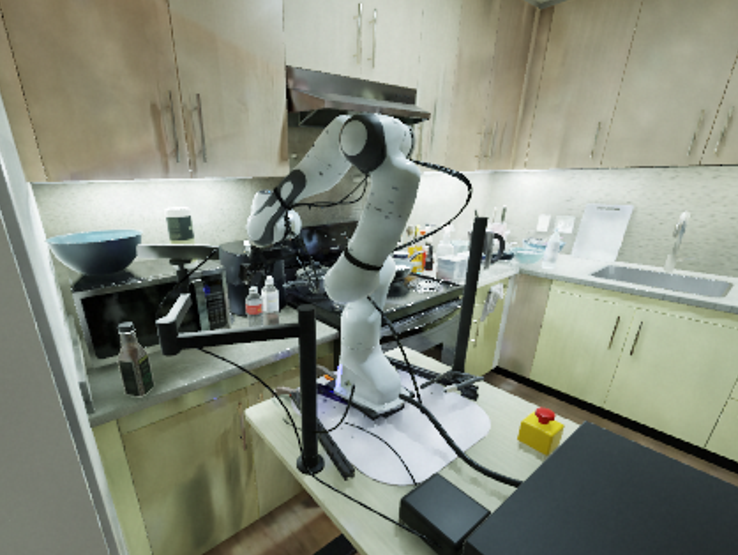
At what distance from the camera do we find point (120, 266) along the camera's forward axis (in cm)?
104.8

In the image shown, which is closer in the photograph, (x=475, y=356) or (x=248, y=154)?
(x=248, y=154)

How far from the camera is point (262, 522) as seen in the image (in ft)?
4.531

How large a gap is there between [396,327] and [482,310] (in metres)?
0.984

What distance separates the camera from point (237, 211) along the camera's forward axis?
1.571 metres

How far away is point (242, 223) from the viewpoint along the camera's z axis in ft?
5.258

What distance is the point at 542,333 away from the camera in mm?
2462

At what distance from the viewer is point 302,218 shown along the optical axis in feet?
6.097

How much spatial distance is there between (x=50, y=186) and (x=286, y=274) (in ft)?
3.265

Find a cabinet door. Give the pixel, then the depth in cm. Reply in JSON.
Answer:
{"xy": [401, 46], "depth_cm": 172.8}

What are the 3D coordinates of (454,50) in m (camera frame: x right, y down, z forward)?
(0.379, -1.144, 2.007)

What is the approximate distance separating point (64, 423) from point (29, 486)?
0.100 meters

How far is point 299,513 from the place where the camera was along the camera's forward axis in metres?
1.451

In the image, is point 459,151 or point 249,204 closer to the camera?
point 249,204

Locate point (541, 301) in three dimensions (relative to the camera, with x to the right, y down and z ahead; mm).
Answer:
(1022, 178, 2440)

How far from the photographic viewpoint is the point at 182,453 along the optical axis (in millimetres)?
995

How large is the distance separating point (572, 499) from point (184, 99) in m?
1.413

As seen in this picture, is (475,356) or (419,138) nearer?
(419,138)
